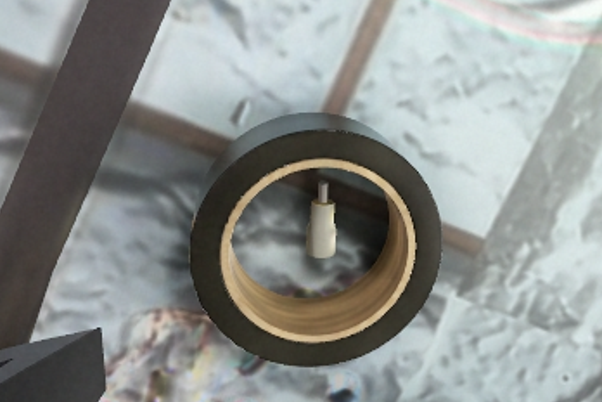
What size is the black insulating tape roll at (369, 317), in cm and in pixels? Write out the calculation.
Physical size ≈ 5.7 cm
Opposite edges: (221, 332), (401, 152)
Size in the image = √((401 − 221)² + (332 − 152)²) = 255 px
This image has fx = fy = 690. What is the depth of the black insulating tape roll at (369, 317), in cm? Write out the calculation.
Depth = focal length × physical size / size in the image = 690 × 5.7 / 255 = 15.4 cm
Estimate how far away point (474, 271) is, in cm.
18.6
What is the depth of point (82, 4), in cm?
15.0
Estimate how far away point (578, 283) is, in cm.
19.4
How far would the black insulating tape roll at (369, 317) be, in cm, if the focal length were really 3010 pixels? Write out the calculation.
Depth = focal length × physical size / size in the image = 3010 × 5.7 / 255 = 67.3 cm
